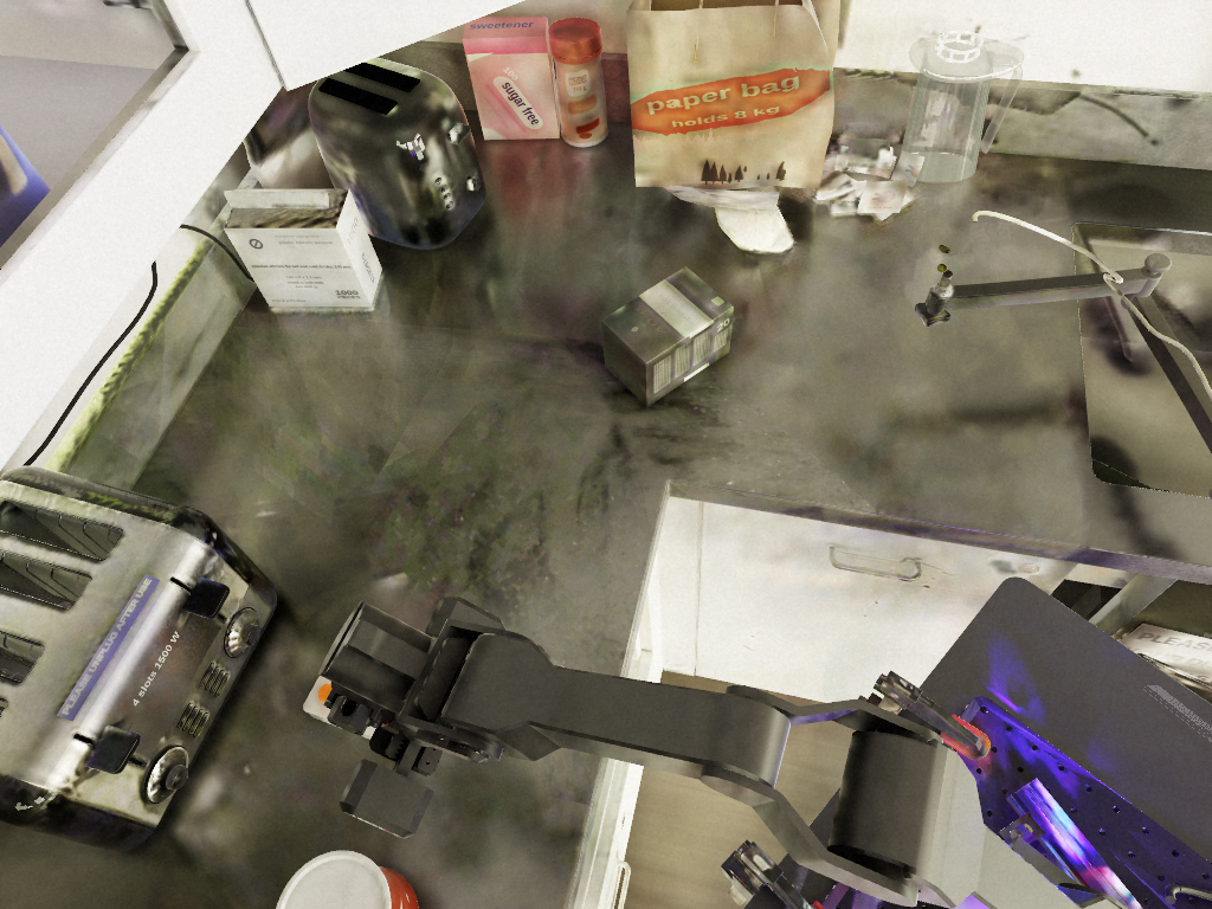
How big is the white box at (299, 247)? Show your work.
Actual size ≈ 16.9 cm
Edge pixels: (235, 247), (373, 247)
Size in the image = 373 - 235 = 138 px
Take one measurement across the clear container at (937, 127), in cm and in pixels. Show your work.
Actual size ≈ 11.9 cm
Edge pixels: (910, 109), (997, 129)
Size in the image = √((997 - 910)² + (129 - 109)²) = 89 px
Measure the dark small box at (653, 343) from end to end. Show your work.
Actual size ≈ 16.1 cm
Edge pixels: (611, 372), (723, 297)
Size in the image = √((723 - 611)² + (372 - 297)²) = 135 px
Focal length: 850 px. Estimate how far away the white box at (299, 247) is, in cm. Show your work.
Distance from the camera = focal length · actual size / size in the image = 850 · 16.9 / 138 = 104.1 cm
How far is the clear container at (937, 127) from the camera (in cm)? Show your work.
Distance from the camera = focal length · actual size / size in the image = 850 · 11.9 / 89 = 113.7 cm
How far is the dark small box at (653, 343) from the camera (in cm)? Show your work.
Distance from the camera = focal length · actual size / size in the image = 850 · 16.1 / 135 = 101.4 cm
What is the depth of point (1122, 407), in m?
1.224
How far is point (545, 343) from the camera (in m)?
1.081
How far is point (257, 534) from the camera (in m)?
0.959
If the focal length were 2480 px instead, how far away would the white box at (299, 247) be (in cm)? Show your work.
Distance from the camera = focal length · actual size / size in the image = 2480 · 16.9 / 138 = 303.7 cm
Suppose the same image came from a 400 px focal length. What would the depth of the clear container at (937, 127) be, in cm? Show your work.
Distance from the camera = focal length · actual size / size in the image = 400 · 11.9 / 89 = 53.5 cm
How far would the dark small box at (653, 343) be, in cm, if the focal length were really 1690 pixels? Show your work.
Distance from the camera = focal length · actual size / size in the image = 1690 · 16.1 / 135 = 201.5 cm
